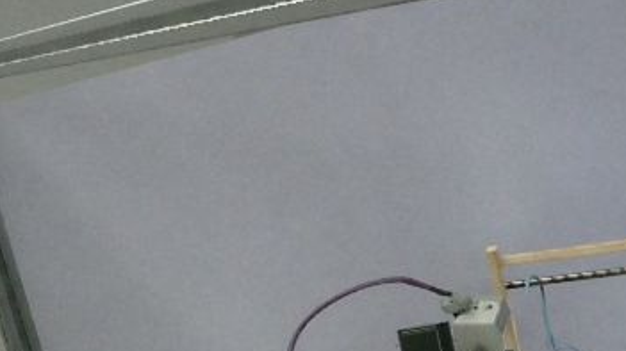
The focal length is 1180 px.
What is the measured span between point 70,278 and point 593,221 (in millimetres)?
747

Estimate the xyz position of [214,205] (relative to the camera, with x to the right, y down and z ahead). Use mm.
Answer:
(-111, 34, 1339)

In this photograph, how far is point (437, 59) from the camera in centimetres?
149.1

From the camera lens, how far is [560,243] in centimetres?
160.1

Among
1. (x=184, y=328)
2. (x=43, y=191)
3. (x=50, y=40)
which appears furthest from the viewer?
(x=184, y=328)

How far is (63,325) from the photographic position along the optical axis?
1252mm

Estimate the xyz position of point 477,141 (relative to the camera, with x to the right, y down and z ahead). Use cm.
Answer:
(21.2, -4.4, 152.5)

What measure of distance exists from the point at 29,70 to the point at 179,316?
19.13 inches

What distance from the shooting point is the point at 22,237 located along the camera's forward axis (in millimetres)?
1228

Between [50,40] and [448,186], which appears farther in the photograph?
[448,186]

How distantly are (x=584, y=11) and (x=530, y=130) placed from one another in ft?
0.62

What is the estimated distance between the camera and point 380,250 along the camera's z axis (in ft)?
4.77

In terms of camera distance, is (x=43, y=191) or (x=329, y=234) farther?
(x=329, y=234)

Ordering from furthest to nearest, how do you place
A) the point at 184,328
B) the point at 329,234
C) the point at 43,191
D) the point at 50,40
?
the point at 329,234 → the point at 184,328 → the point at 43,191 → the point at 50,40

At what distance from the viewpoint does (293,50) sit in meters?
1.39

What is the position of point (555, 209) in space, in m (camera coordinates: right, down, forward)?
(0.328, 0.046, 1.595)

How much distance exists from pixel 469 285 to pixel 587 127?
0.29 meters

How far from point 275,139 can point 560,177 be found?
0.44 meters

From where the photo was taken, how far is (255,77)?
1.36m

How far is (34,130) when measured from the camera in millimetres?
1232

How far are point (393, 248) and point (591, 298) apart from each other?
340mm

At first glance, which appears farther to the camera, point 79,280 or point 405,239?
point 405,239

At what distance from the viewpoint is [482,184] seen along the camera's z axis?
5.024 feet
